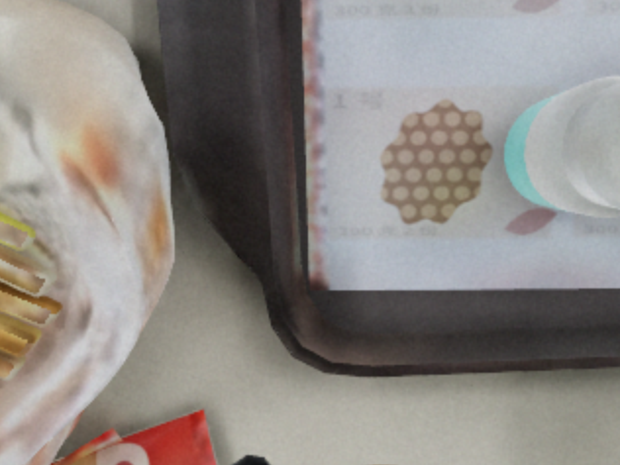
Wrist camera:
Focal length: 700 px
- Between the small bottle at [558, 175] and the point at [342, 179], what's the distance? (Unit: centimeters) No need to be exact.
- 9 centimetres.
- Between the point at [434, 87] and the point at [281, 301], what's the distance? (Unit: centimeters) No need to be exact.
- 9 centimetres.
- Between the point at [246, 97] and the point at [338, 144], what's the distance? (Unit: centimeters) No need to be exact.
- 4 centimetres.
- Between the point at [411, 159] and the point at [524, 283], what's the distance? (Unit: centimeters) No need to be exact.
- 6 centimetres.
- Guess how far the small bottle at [558, 175] is from the lens. (Unit: centimeters) No need to be exact.
- 18 centimetres.
